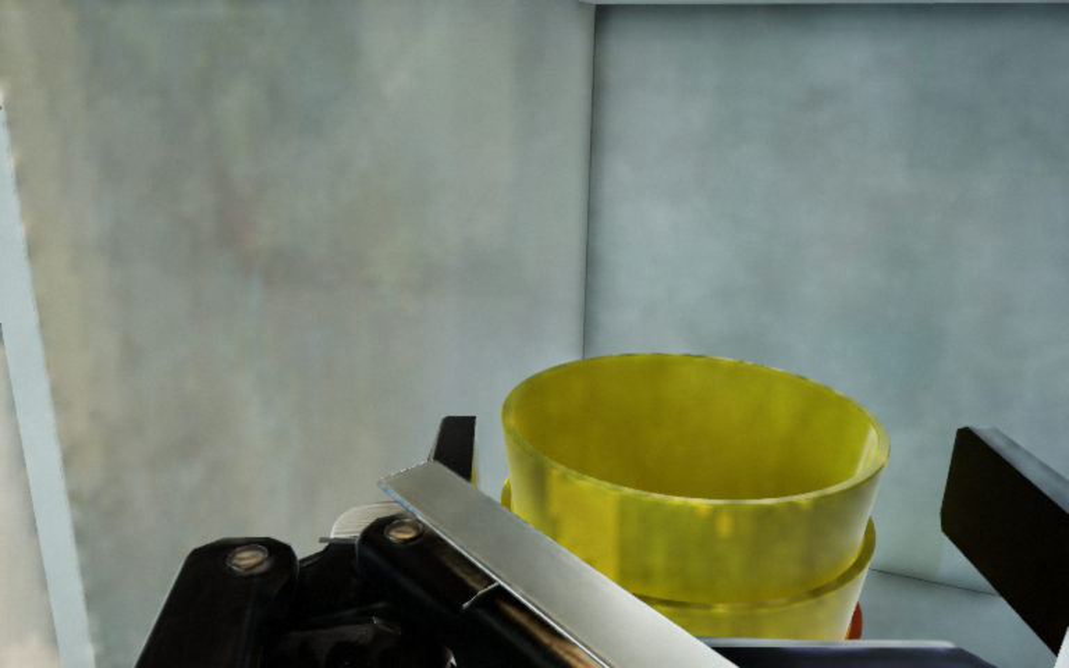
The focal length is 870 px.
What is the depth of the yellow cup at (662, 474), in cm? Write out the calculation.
Actual span ≈ 6.7 cm
Endpoints: (506, 457), (875, 498)
Apparent span = sqrt((875 - 506)^2 + (498 - 457)^2) = 371 px
Distance = focal length * actual span / apparent span = 870 * 6.7 / 371 = 15.7 cm
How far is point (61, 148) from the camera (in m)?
0.134
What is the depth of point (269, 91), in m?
0.177
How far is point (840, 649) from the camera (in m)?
0.096
